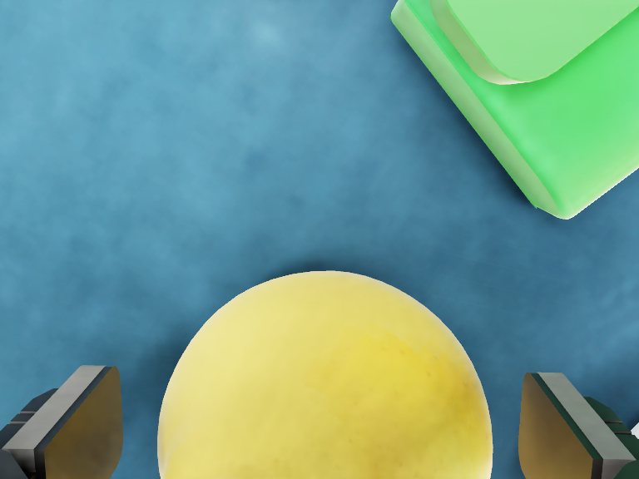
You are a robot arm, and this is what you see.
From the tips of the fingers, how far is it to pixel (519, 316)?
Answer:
~2.6 inches
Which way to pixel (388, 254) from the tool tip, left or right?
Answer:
right
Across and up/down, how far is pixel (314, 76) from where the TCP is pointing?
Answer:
0.1 inches to the left, 2.8 inches up
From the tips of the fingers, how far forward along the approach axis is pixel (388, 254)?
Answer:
~1.4 inches
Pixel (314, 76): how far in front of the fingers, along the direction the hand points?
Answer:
~1.5 inches
